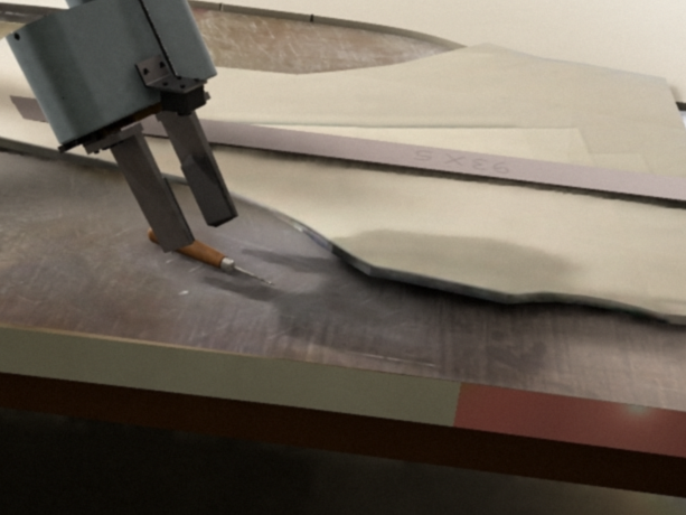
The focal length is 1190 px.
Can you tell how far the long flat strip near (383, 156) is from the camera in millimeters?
1073 mm
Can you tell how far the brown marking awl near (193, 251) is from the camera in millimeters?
901 mm
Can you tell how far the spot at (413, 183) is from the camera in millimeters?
1049 mm
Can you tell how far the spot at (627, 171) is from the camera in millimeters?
1093 mm
